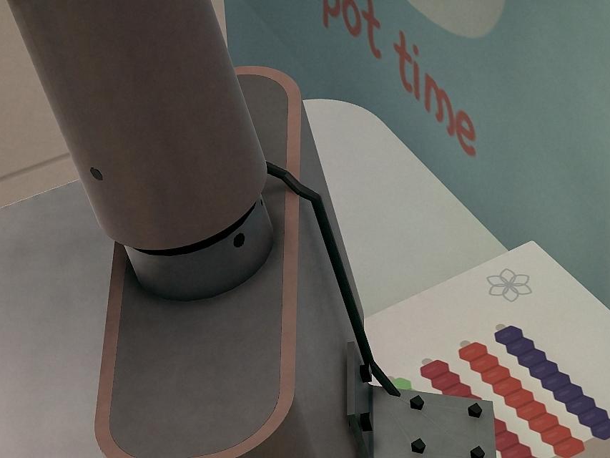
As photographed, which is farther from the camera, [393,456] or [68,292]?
[68,292]

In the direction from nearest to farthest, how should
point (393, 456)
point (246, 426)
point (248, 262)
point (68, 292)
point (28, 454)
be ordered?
1. point (246, 426)
2. point (248, 262)
3. point (393, 456)
4. point (28, 454)
5. point (68, 292)

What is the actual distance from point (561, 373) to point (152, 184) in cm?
32.8

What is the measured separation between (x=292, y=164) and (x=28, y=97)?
1733 millimetres

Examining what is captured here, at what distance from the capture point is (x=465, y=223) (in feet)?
3.277

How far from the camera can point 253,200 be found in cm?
56.1

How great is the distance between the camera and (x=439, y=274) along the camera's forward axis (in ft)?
3.198

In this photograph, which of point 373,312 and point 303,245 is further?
point 373,312

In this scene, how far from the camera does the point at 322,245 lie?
2.027 feet

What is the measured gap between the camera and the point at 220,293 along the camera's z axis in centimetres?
57.2

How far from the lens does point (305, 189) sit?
0.592 metres

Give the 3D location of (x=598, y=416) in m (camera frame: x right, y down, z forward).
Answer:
(0.103, 0.066, 0.823)

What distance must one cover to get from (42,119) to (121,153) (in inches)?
69.31

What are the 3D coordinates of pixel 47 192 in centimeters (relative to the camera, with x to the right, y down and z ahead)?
(-11.3, -1.6, 102.6)

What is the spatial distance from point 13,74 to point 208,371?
5.964 feet

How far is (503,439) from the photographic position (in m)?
0.816

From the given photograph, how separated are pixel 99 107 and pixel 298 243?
74mm

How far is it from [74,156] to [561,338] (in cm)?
34.1

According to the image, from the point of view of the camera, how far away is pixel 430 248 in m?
0.987

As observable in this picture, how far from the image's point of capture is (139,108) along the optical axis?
1.736 feet

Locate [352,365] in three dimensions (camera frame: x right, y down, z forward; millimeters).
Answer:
(13, 36, 618)

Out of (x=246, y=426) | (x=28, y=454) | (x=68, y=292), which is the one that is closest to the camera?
(x=246, y=426)

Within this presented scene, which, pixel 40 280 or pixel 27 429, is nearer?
pixel 27 429
